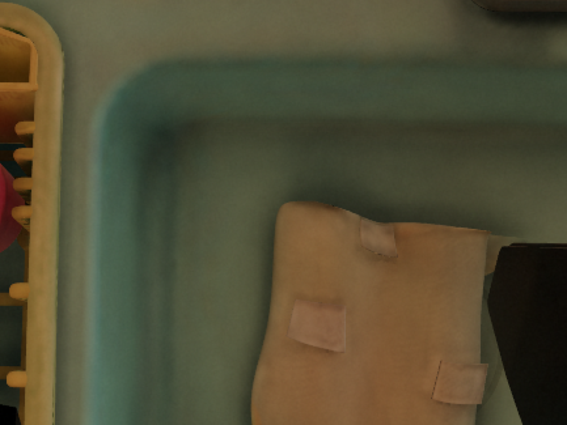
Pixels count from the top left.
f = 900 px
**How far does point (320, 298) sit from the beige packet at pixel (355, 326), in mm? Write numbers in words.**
fifteen millimetres

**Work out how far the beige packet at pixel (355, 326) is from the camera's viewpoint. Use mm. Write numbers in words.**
two hundred ninety-eight millimetres

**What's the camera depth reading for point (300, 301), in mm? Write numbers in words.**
two hundred ninety-eight millimetres

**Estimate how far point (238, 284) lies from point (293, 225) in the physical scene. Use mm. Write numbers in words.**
thirty-one millimetres

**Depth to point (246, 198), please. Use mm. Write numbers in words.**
three hundred twenty-one millimetres

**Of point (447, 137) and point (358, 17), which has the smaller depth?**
point (358, 17)

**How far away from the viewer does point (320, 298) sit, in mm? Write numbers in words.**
two hundred ninety-eight millimetres

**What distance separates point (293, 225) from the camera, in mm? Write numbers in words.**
three hundred four millimetres

